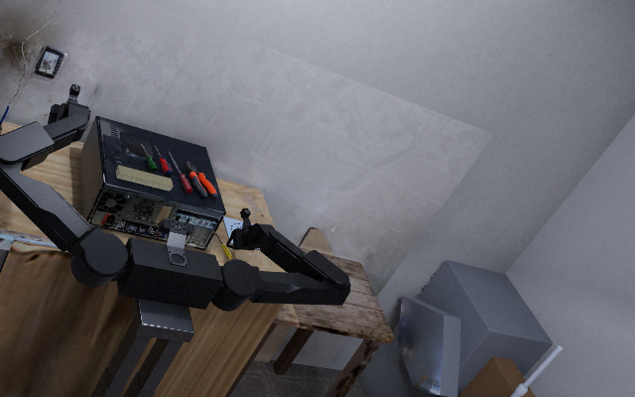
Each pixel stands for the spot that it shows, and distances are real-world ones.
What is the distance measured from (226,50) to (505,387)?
1942mm

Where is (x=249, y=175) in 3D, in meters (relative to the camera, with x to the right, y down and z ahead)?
(-0.282, -0.097, 3.112)

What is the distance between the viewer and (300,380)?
12.692ft

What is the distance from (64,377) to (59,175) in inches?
27.92

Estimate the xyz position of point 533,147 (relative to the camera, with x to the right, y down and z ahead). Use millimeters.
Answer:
(1002, -237, 3480)

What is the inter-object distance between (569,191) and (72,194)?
94.85 inches

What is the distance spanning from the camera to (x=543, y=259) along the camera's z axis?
3798mm

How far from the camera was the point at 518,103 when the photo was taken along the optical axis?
10.796 ft

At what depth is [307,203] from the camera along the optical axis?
10.822 ft

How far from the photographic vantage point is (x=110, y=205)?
7.866 ft

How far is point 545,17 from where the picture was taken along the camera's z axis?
3.05 m

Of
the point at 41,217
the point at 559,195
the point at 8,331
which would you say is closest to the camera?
the point at 41,217

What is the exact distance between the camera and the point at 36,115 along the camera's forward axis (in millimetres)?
2680

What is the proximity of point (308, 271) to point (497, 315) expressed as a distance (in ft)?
4.87

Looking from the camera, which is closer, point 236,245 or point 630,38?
point 236,245

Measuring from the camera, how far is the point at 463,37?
9.825 feet

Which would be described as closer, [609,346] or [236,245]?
[236,245]
